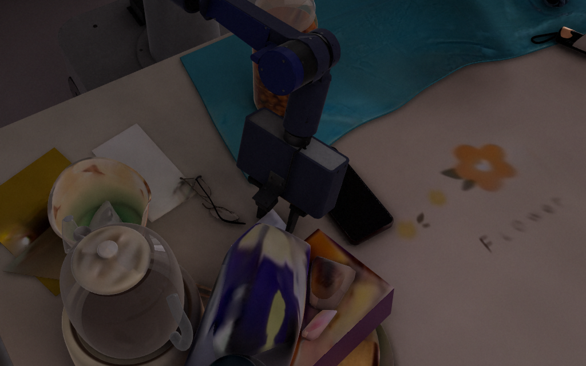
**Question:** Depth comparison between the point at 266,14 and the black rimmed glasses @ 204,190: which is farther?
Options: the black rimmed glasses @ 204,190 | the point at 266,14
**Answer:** the black rimmed glasses @ 204,190

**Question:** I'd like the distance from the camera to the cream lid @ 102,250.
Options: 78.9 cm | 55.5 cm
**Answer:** 78.9 cm

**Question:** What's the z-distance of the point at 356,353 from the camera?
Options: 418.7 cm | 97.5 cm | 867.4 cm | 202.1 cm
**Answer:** 97.5 cm

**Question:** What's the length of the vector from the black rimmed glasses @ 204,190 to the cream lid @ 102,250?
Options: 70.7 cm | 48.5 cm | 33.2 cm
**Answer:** 33.2 cm

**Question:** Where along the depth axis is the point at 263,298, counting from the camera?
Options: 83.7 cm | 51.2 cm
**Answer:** 83.7 cm

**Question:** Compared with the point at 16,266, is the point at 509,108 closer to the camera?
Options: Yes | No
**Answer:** No

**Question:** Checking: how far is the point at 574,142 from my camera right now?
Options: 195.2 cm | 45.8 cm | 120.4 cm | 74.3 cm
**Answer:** 120.4 cm

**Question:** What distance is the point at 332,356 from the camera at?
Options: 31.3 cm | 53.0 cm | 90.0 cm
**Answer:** 90.0 cm

